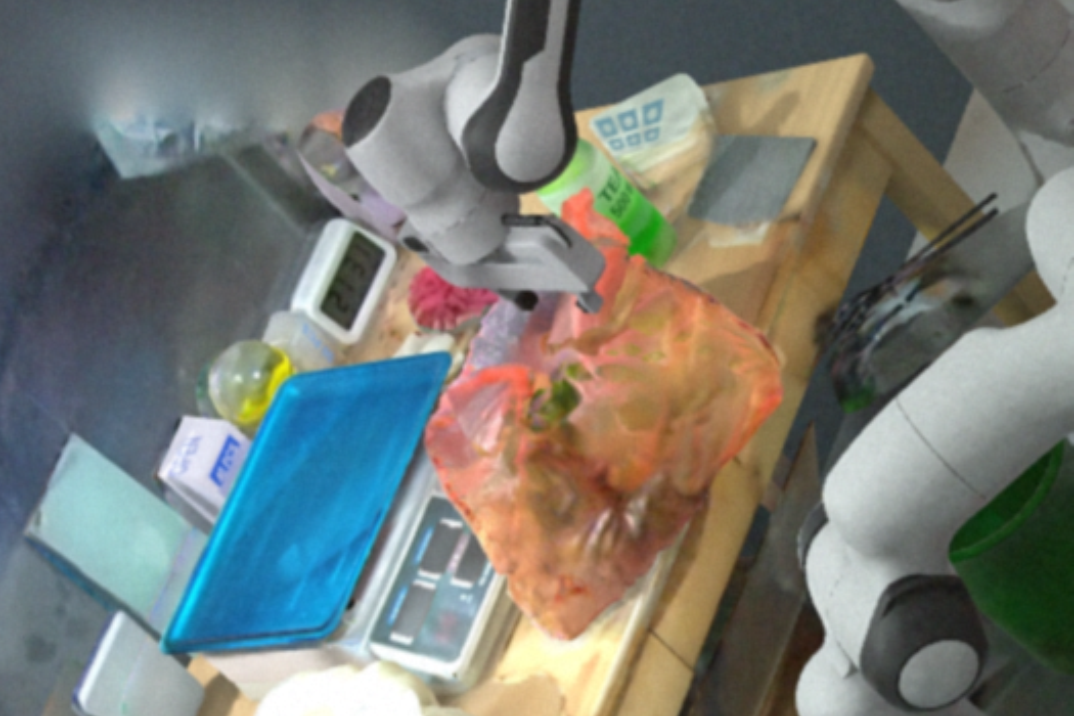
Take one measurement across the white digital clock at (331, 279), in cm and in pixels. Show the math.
True span: about 9.5 cm
Opposite edges: (296, 262), (376, 302)
Span in the image = sqrt((376 - 296)^2 + (302 - 262)^2) = 89 px
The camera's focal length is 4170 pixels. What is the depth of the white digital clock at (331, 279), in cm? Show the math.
Distance = focal length * true span / span in the image = 4170 * 9.5 / 89 = 445.1 cm
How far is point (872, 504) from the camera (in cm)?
325.0
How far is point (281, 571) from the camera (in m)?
4.040
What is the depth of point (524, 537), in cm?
380.8
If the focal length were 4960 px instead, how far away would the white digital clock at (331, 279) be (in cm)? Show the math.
Distance = focal length * true span / span in the image = 4960 * 9.5 / 89 = 529.4 cm
